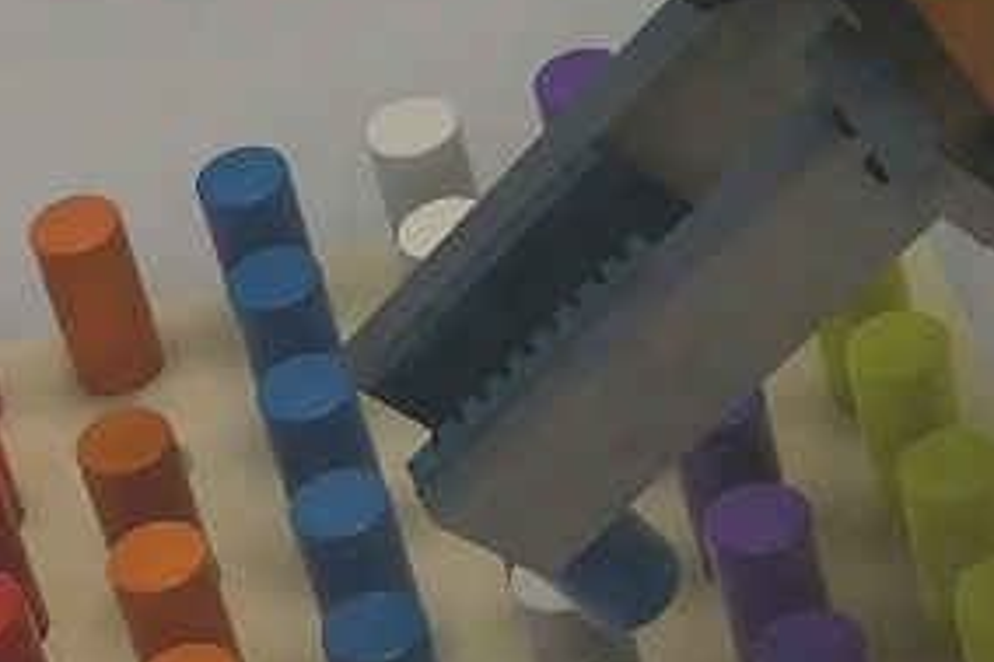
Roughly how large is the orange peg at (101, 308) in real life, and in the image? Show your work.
Actual size ≈ 3.1 cm
Opposite edges: (66, 200), (129, 391)
Size in the image = √((129 − 66)² + (391 − 200)²) = 201 px
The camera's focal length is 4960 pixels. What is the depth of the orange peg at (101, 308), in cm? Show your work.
Distance = focal length × actual size ÷ size in the image = 4960 × 3.1 ÷ 201 = 76.5 cm
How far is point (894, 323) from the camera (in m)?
0.679
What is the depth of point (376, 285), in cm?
76.3
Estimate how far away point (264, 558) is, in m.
0.720
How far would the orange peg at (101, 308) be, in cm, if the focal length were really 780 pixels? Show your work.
Distance = focal length × actual size ÷ size in the image = 780 × 3.1 ÷ 201 = 12.0 cm
